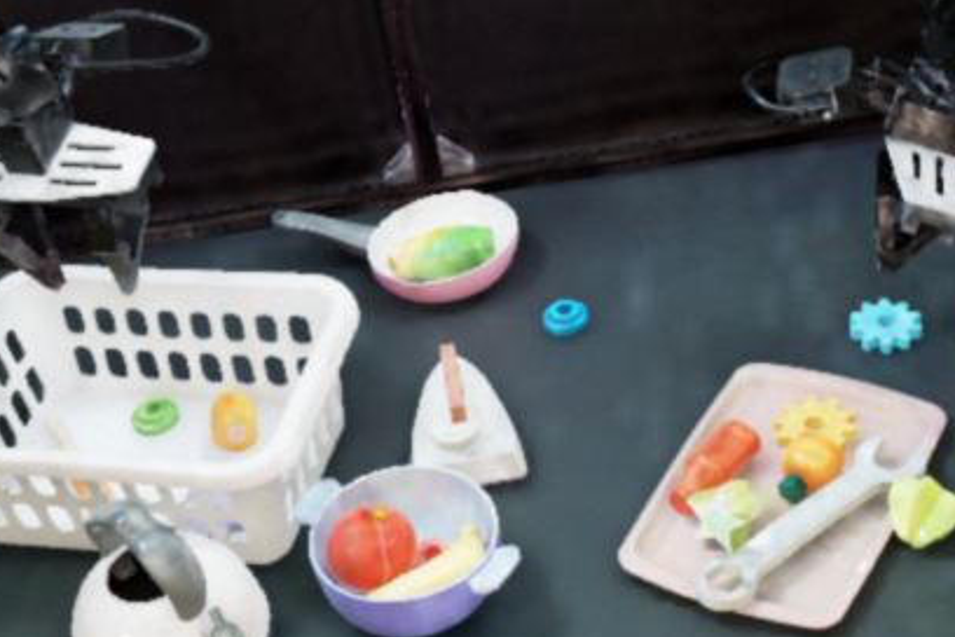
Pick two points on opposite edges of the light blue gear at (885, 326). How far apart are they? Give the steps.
Actual size ≈ 5.0 cm
Edge pixels: (849, 326), (922, 326)
Size in the image = 922 - 849 = 73 px
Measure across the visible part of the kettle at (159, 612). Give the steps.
Actual size ≈ 11.7 cm
Edge pixels: (77, 601), (268, 627)
Size in the image = √((268 - 77)² + (627 - 601)²) = 193 px
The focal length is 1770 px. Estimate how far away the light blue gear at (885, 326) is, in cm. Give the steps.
Distance from the camera = focal length · actual size / size in the image = 1770 · 5.0 / 73 = 121.2 cm
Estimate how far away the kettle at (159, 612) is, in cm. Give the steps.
Distance from the camera = focal length · actual size / size in the image = 1770 · 11.7 / 193 = 107.3 cm
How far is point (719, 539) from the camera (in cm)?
111.3
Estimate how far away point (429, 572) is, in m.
1.091
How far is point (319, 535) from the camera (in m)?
1.119
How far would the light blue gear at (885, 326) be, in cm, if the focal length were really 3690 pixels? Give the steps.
Distance from the camera = focal length · actual size / size in the image = 3690 · 5.0 / 73 = 252.7 cm
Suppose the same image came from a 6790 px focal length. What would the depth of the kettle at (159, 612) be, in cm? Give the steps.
Distance from the camera = focal length · actual size / size in the image = 6790 · 11.7 / 193 = 411.6 cm
